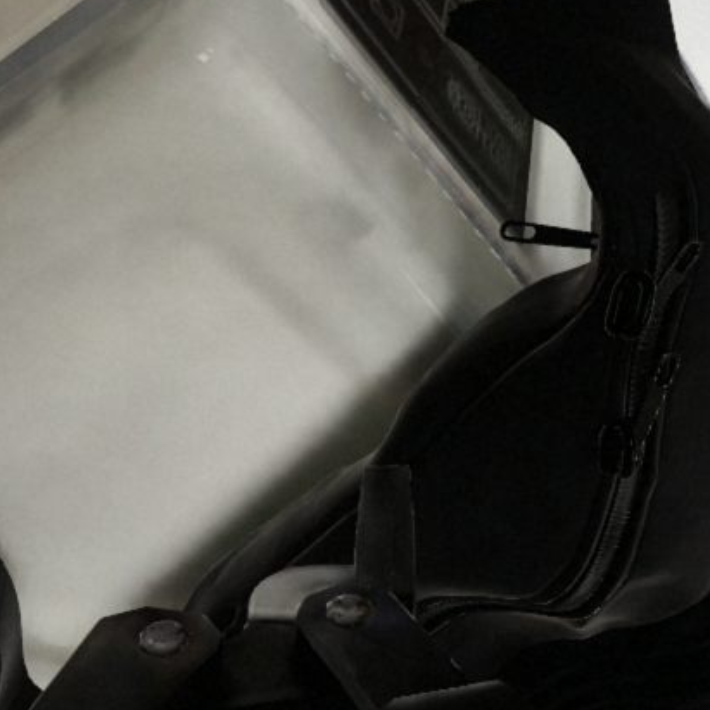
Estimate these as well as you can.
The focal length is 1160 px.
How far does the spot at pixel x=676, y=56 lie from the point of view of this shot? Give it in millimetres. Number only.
264
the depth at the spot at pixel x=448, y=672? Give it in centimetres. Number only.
11.0
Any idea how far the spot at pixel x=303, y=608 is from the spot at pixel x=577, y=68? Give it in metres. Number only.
0.157
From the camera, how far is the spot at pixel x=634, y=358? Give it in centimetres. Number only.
24.8
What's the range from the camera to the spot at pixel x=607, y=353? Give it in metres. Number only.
0.249
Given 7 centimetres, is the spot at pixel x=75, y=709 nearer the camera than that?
No.
